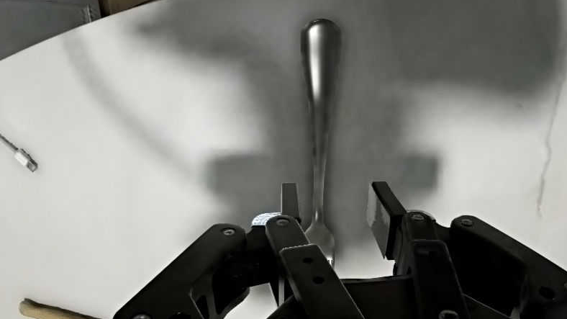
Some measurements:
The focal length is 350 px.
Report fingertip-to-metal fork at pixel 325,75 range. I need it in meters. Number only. 0.069
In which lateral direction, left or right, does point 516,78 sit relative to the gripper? right
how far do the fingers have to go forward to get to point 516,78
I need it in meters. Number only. 0.046
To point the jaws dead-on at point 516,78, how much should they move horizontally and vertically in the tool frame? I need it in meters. right 0.131 and up 0.062
